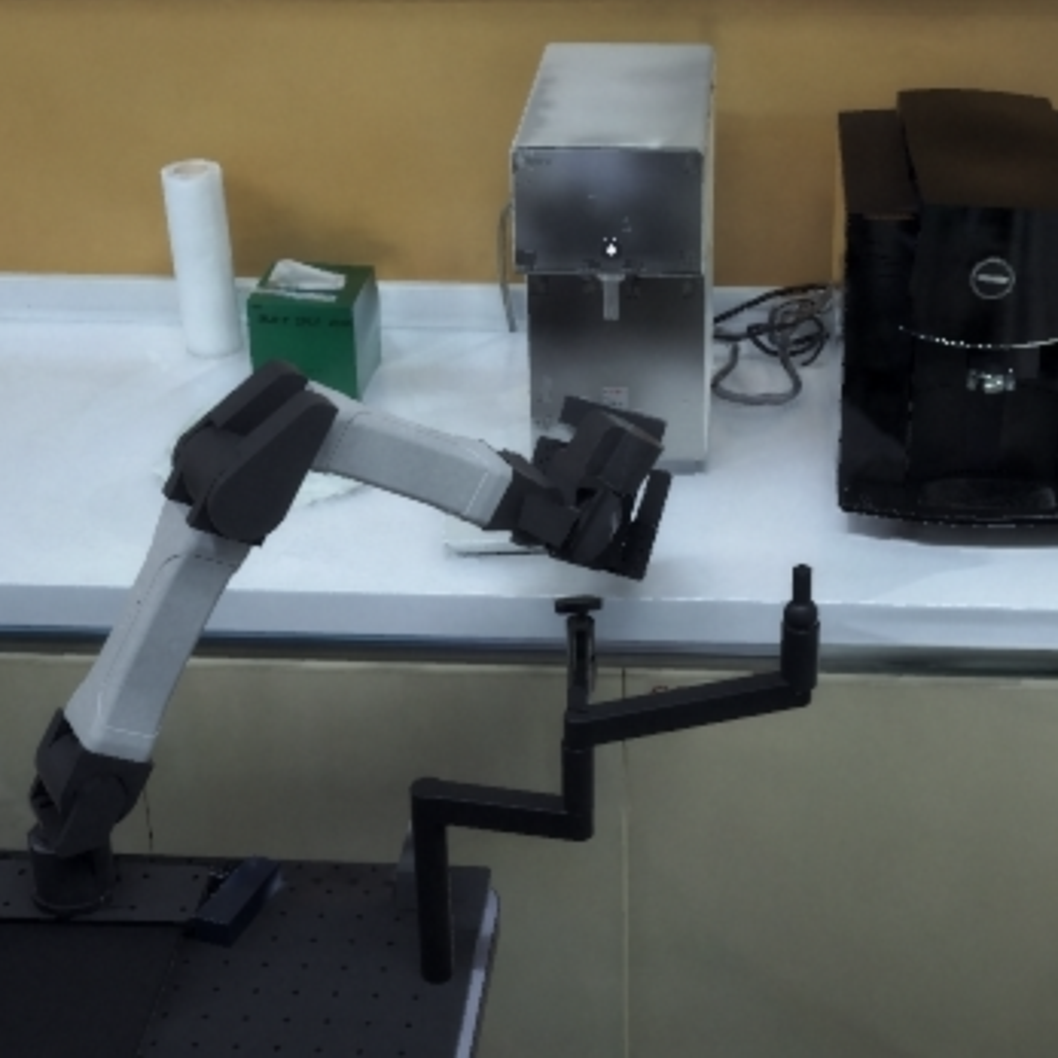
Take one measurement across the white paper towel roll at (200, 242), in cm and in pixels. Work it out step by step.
Actual size ≈ 22.7 cm
Opposite edges: (189, 158), (216, 359)
Size in pixels = √((216 − 189)² + (359 − 158)²) = 203 px
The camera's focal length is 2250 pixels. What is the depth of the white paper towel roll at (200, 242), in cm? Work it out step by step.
Distance from the camera = focal length × actual size ÷ size in pixels = 2250 × 22.7 ÷ 203 = 251.6 cm
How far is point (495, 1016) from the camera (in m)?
2.340
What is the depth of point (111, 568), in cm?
212.4
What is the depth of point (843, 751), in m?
2.174
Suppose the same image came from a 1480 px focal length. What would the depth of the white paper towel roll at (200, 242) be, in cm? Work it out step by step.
Distance from the camera = focal length × actual size ÷ size in pixels = 1480 × 22.7 ÷ 203 = 165.5 cm
